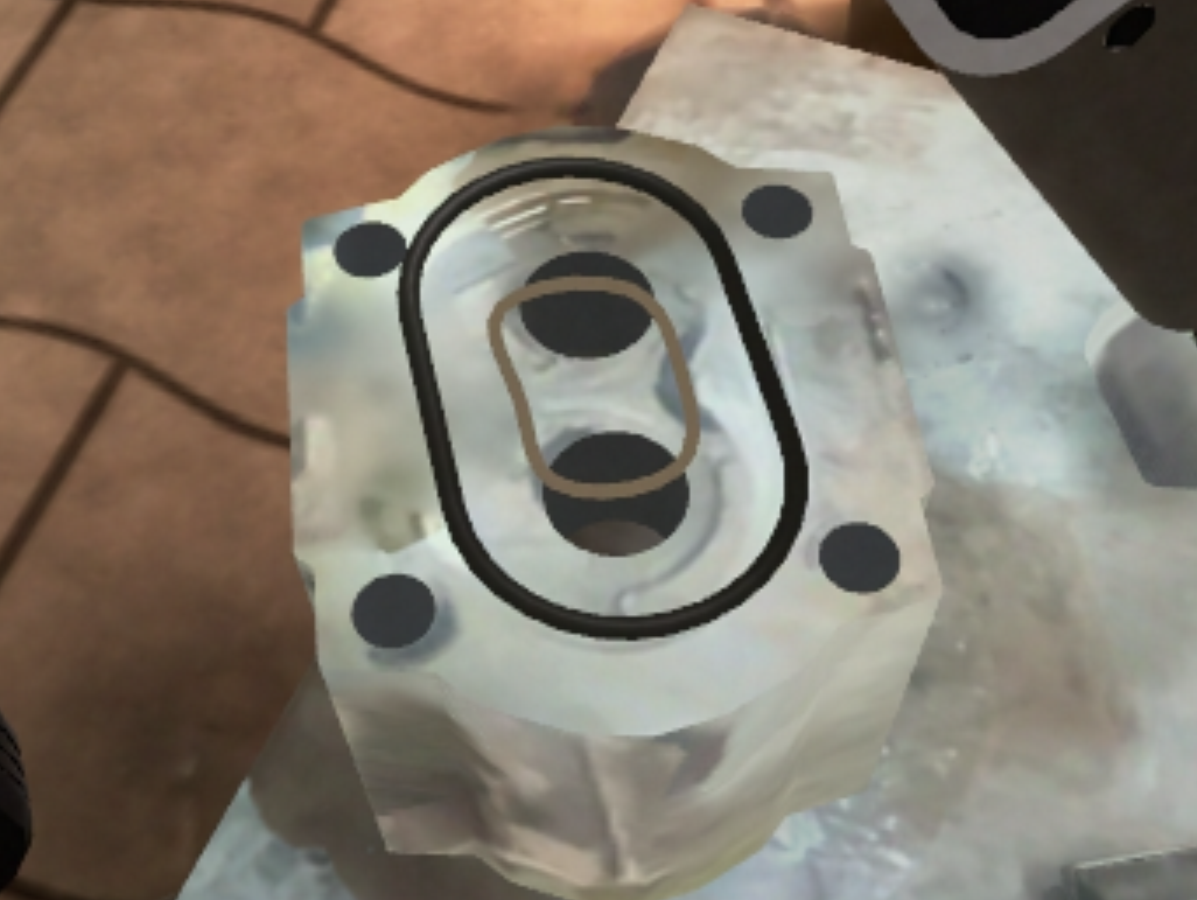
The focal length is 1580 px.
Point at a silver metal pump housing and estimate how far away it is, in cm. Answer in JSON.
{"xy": [659, 737], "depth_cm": 22.7}
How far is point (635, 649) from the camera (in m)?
0.23
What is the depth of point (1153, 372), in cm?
32.8
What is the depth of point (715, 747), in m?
0.24
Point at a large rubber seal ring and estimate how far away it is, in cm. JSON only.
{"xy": [432, 236], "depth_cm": 26.9}
